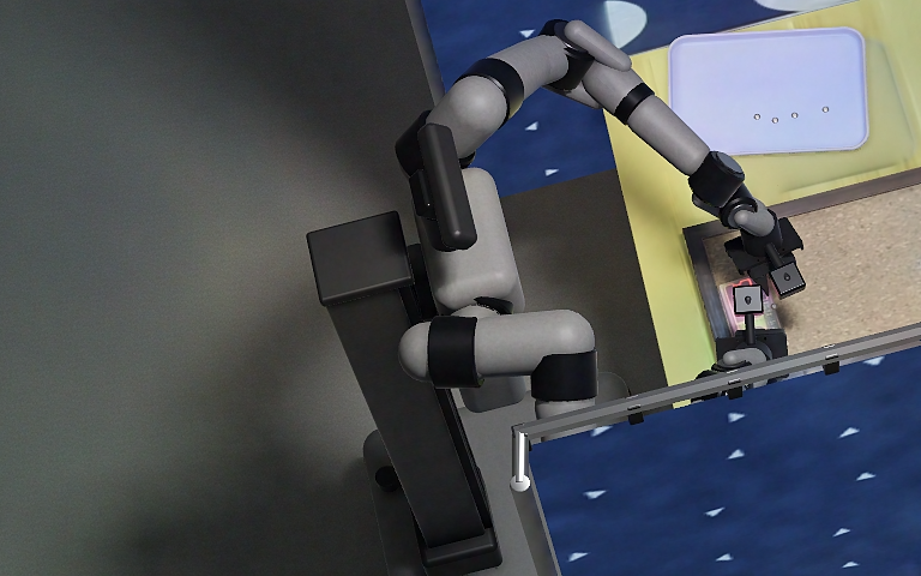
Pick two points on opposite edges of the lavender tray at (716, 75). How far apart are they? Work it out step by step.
Real size: about 30.8 cm
Edge pixels: (668, 97), (866, 87)
Size in the image = sqrt((866 - 668)^2 + (97 - 87)^2) = 198 px
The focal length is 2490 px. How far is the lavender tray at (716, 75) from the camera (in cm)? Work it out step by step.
Distance from the camera = focal length * real size / size in the image = 2490 * 30.8 / 198 = 387.3 cm
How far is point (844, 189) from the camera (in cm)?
377.9
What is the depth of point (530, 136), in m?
4.087
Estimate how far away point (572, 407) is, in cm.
322.6
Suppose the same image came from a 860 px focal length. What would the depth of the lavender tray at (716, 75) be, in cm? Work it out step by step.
Distance from the camera = focal length * real size / size in the image = 860 * 30.8 / 198 = 133.8 cm
